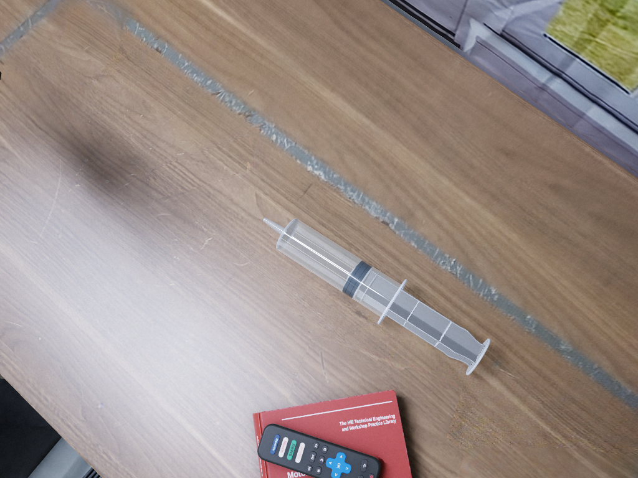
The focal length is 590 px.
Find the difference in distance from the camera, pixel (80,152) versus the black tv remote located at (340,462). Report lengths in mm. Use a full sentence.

From the viewpoint, pixel (80,152) is farther than the black tv remote located at (340,462) by approximately 173mm.

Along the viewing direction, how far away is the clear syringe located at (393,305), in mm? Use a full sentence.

Looking through the camera, the clear syringe located at (393,305) is about 711mm away.

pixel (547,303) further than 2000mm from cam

no

